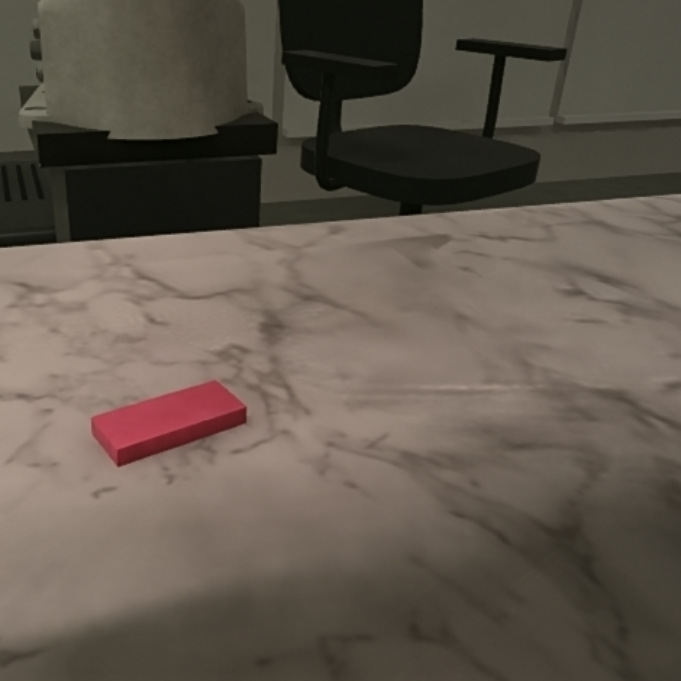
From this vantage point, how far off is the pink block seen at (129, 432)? 0.210 metres
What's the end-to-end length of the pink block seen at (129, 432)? 0.044 metres
